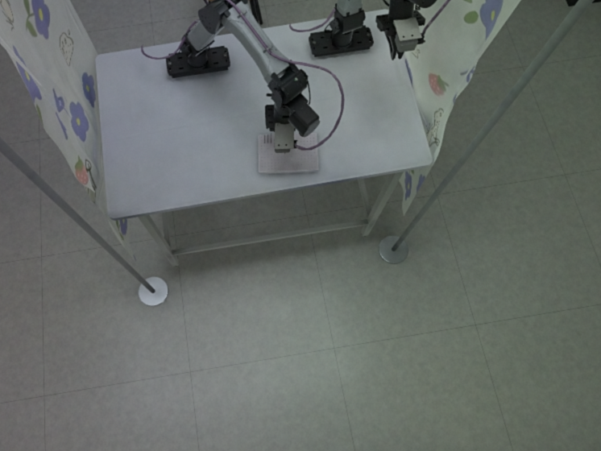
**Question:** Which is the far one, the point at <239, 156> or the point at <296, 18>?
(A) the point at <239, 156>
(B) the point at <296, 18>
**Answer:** B

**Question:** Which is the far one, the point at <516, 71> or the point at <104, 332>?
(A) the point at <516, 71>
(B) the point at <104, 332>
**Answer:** A

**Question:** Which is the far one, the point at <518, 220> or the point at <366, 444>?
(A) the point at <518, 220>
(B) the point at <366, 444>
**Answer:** A

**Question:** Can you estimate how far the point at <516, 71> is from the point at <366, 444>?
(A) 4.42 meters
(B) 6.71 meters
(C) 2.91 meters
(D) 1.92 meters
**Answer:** D

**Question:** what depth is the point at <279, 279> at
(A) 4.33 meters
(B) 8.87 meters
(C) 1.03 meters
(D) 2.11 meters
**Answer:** D

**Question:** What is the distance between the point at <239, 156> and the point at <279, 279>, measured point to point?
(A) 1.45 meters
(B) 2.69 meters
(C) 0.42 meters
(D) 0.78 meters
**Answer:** D

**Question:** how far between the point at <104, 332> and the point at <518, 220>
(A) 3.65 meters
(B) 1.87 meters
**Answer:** B

